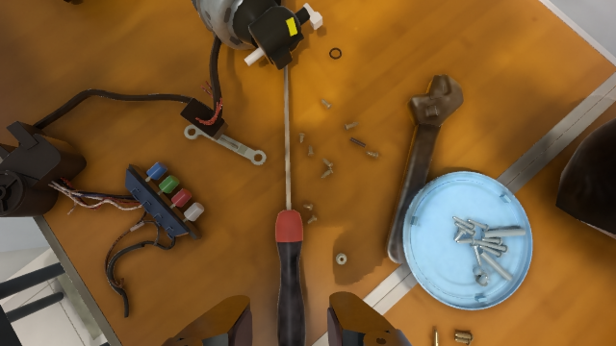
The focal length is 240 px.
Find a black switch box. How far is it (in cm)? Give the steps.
Position in the image: (56, 160)
Endpoints: (43, 130), (43, 215)
Span in the image = 215 - 130 = 85 px
Physical span ≈ 8.6 cm
Depth = focal length * physical span / span in the image = 240 * 8.6 / 85 = 24.3 cm
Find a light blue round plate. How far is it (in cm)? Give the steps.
Position in the image: (465, 189)
Endpoints: (445, 175), (489, 307)
Span in the image = sqrt((489 - 445)^2 + (307 - 175)^2) = 139 px
Physical span ≈ 12.8 cm
Depth = focal length * physical span / span in the image = 240 * 12.8 / 139 = 22.1 cm
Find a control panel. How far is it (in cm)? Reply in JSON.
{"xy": [177, 228], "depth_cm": 22.2}
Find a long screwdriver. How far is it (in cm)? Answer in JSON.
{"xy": [291, 226], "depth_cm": 21.1}
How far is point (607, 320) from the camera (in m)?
0.221
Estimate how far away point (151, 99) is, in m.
0.233
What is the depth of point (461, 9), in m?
0.278
